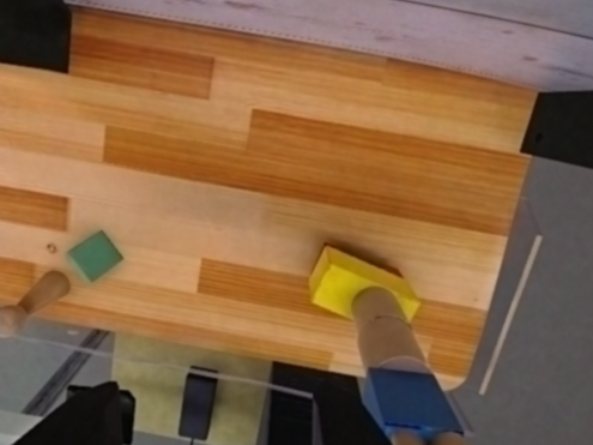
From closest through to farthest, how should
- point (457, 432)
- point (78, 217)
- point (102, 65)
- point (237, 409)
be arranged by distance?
point (457, 432)
point (102, 65)
point (78, 217)
point (237, 409)

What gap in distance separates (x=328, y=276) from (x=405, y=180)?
3.75 inches

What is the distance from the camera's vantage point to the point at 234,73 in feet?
0.779

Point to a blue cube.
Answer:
(413, 410)

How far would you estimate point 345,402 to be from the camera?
101 millimetres

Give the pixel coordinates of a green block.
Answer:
(91, 251)

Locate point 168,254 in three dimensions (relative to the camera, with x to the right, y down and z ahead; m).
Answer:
(-0.101, 0.024, 0.282)

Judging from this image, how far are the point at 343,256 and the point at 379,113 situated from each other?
102mm

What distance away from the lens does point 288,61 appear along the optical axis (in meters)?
0.235

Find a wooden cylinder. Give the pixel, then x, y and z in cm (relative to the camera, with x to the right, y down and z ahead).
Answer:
(367,300), at (3.9, 4.2, 21.4)

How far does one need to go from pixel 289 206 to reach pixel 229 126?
74 millimetres

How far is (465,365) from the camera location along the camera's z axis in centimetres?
31.5

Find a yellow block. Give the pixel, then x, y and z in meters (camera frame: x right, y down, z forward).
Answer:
(349, 275), at (0.031, 0.030, 0.224)

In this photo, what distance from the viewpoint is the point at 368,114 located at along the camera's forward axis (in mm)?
248

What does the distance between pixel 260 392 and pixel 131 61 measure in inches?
28.03

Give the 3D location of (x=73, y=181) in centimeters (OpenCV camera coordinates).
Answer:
(-17.0, -3.1, 26.1)

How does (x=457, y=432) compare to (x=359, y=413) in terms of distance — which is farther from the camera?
(x=457, y=432)

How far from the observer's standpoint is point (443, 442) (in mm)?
142

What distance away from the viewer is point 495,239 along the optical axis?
0.280m

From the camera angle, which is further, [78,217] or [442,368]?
[442,368]

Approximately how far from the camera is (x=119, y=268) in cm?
28.5
